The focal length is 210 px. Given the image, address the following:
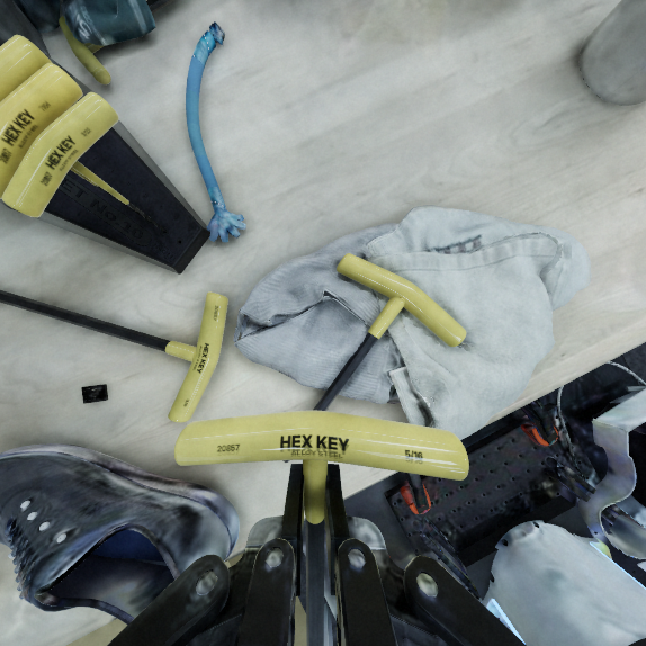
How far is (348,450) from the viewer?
87 mm

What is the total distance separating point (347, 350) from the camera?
0.660 feet

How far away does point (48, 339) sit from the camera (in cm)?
20.5

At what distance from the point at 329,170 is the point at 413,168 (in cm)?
9.4

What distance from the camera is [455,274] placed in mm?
211

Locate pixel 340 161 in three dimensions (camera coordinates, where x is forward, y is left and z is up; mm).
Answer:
(234, -17, 178)

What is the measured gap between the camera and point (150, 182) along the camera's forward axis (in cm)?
19.4

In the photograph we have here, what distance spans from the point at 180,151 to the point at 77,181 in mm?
100

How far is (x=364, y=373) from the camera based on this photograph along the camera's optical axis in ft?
0.671

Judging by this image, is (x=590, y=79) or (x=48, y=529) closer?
(x=48, y=529)

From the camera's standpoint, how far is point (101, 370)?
0.680 ft

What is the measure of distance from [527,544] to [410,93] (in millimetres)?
560

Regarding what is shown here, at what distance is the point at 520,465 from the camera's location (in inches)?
13.40

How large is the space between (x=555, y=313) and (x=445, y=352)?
15.1cm

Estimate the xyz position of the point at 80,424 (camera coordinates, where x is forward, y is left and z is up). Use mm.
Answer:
(204, 252, -105)

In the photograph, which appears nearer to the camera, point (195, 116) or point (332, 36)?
point (195, 116)

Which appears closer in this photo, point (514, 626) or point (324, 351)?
point (324, 351)
